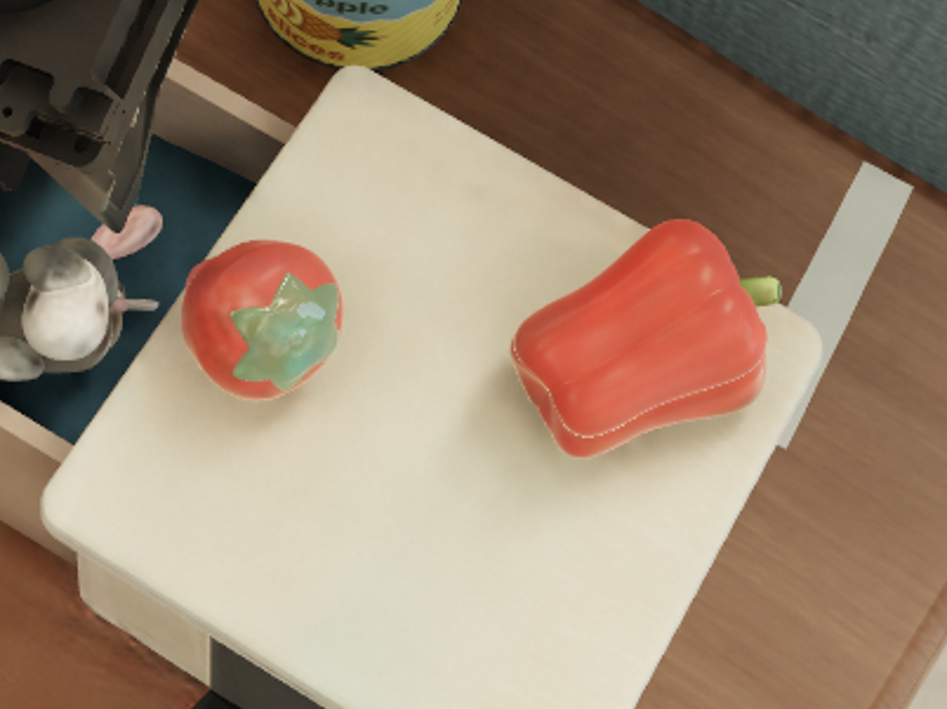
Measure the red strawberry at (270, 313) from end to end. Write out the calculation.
Actual size ≈ 4.0 cm
Endpoints: (191, 354), (336, 281)
Size in the image = √((336 - 191)² + (354 - 281)²) = 162 px
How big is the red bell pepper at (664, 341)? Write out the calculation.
Actual size ≈ 6.4 cm
Endpoints: (546, 426), (756, 277)
Size in the image = √((756 - 546)² + (426 - 277)²) = 257 px
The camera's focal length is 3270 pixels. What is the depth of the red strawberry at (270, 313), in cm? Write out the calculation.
Distance = focal length · actual size / size in the image = 3270 · 4.0 / 162 = 80.7 cm
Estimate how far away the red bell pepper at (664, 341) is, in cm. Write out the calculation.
Distance = focal length · actual size / size in the image = 3270 · 6.4 / 257 = 81.4 cm
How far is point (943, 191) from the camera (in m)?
0.969
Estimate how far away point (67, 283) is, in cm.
82.8
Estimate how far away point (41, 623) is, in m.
0.901
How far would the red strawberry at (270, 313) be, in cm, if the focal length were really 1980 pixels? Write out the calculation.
Distance = focal length · actual size / size in the image = 1980 · 4.0 / 162 = 48.9 cm
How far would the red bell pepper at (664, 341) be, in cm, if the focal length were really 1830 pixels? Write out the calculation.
Distance = focal length · actual size / size in the image = 1830 · 6.4 / 257 = 45.6 cm
